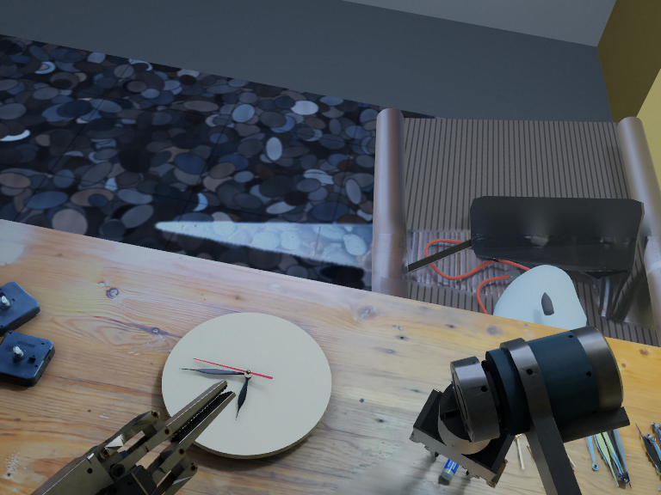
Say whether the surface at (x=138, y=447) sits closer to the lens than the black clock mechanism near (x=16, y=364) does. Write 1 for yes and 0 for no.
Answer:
1
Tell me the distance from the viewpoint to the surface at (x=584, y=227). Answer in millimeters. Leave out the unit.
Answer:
1740
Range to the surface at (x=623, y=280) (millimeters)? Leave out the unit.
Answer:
1682
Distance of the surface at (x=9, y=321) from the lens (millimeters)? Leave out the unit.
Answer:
877
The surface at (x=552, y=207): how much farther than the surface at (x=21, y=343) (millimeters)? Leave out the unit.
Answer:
945
